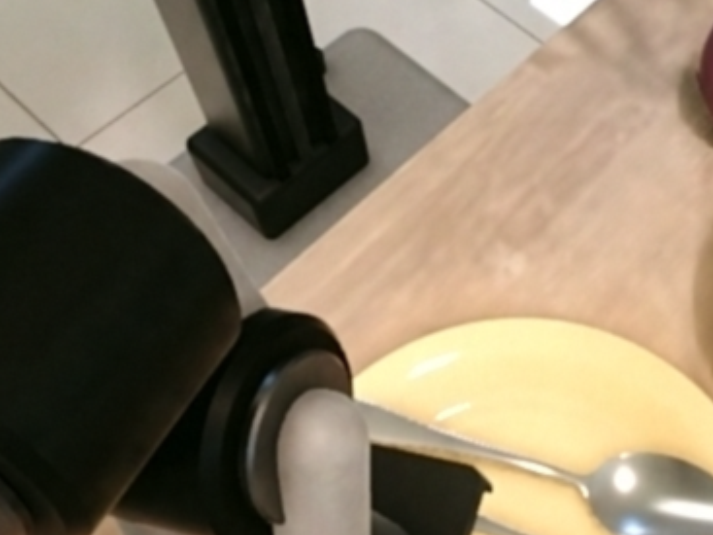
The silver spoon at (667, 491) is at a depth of 0.461 m.
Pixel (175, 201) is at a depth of 0.234 m.
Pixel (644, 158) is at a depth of 0.561 m.
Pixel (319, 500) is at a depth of 0.250 m.
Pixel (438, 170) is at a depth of 0.576 m.
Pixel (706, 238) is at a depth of 0.532 m.
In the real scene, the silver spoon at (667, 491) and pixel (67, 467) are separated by 0.336 m, point to point.
